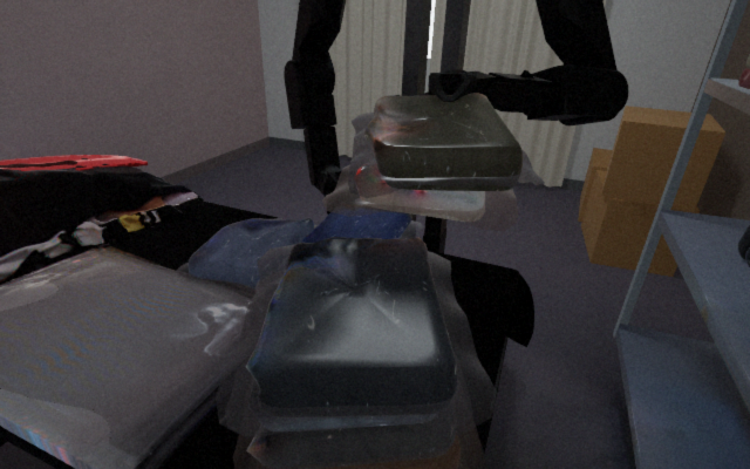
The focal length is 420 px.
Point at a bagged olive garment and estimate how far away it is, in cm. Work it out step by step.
Location: (456, 129)
Opposite edges: (352, 148), (516, 139)
Apparent size = √((516 - 352)² + (148 - 139)²) = 164 px
Actual size ≈ 19.4 cm
Distance = focal length · actual size / apparent size = 420 · 19.4 / 164 = 49.7 cm
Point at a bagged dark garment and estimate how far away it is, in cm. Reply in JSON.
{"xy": [353, 359], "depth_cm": 29.8}
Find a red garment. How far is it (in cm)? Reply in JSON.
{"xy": [111, 162], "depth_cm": 102.6}
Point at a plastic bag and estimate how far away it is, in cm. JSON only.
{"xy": [124, 360], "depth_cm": 53.1}
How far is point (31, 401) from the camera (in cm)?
47.0
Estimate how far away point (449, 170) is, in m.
0.42
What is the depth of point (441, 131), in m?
0.46
